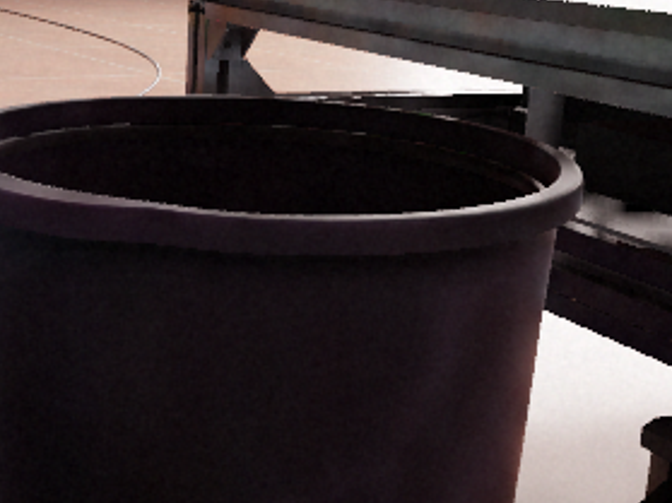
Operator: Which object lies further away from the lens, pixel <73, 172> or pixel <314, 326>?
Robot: pixel <73, 172>
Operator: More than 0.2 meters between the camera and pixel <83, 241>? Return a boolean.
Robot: true
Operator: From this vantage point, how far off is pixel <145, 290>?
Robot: 0.409 meters
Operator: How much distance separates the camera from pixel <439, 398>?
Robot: 0.447 meters
